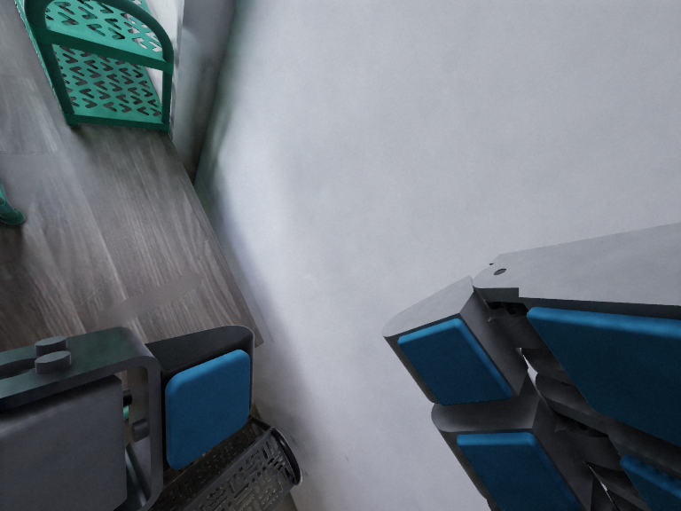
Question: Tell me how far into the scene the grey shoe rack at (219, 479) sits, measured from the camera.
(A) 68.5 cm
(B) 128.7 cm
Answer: A

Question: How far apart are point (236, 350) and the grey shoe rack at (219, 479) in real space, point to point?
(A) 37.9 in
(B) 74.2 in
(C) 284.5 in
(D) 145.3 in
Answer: A

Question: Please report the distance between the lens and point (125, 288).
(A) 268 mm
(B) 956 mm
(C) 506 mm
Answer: C

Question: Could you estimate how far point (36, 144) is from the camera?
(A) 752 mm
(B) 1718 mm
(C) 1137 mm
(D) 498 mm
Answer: D

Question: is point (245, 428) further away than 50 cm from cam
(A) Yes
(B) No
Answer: A

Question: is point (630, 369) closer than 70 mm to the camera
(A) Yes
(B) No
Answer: A

